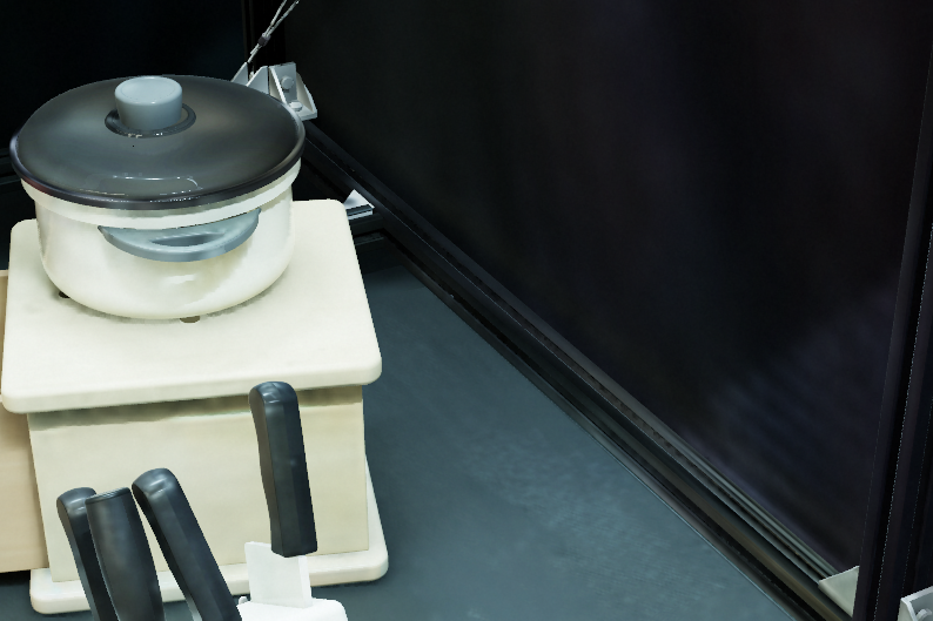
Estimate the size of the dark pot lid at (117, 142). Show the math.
Actual size ≈ 12.0 cm
Edge pixels: (9, 142), (305, 142)
Size in pixels = 305 - 9 = 296 px
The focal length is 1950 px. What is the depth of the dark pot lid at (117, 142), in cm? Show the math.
Distance from the camera = focal length * actual size / size in pixels = 1950 * 12.0 / 296 = 79.1 cm
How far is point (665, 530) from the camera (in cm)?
88.2
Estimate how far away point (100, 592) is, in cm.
62.2
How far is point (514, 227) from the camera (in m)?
1.010
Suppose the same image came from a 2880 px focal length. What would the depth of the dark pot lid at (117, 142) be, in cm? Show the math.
Distance from the camera = focal length * actual size / size in pixels = 2880 * 12.0 / 296 = 116.8 cm
